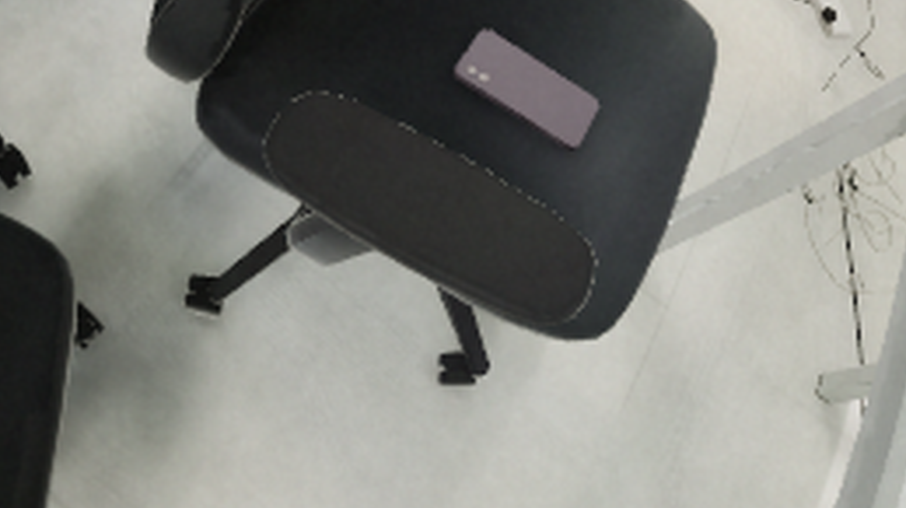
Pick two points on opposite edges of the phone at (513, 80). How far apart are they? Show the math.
Real size ~ 14.7 cm
Edges: (465, 49), (587, 128)
Size in the image = sqrt((587 - 465)**2 + (128 - 49)**2) = 145 px
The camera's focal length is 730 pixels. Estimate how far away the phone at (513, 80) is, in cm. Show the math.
Distance = focal length * real size / size in the image = 730 * 14.7 / 145 = 74.0 cm
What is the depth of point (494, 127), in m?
0.71
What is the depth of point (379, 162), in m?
0.49
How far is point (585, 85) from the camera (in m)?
0.77
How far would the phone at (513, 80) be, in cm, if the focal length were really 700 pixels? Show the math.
Distance = focal length * real size / size in the image = 700 * 14.7 / 145 = 71.0 cm
